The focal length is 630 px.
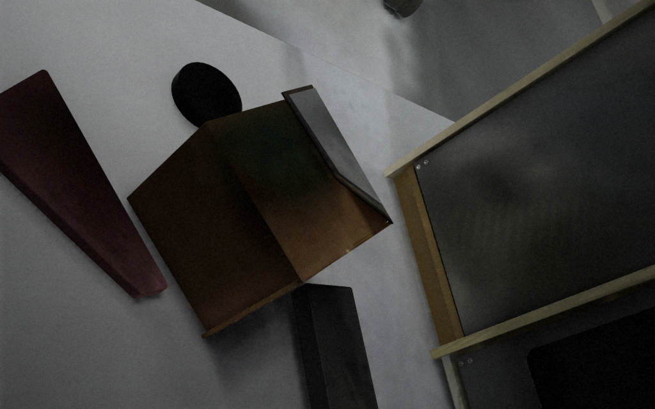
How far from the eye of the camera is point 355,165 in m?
0.615

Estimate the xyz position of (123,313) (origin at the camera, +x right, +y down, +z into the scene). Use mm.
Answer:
(-175, 94, 540)

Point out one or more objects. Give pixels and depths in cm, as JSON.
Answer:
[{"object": "carton", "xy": [244, 177], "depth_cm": 51.0}]

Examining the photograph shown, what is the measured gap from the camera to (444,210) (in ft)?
2.731

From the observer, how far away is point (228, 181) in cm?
51.4

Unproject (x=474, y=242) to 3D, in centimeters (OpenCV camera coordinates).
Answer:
(18.4, 4.8, 79.1)

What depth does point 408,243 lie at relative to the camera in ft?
2.876

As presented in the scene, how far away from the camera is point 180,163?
53.8 centimetres

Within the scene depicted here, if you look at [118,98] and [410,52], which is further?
[410,52]

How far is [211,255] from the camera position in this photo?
0.552 meters

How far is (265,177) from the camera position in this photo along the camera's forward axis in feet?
1.732

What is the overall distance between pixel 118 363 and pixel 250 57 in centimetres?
45.0

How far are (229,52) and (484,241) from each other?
1.308ft

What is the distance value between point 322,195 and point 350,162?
63 mm

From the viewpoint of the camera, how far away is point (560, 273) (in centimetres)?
70.3

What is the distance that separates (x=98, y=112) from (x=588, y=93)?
1.734 feet

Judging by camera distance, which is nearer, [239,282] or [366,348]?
[239,282]
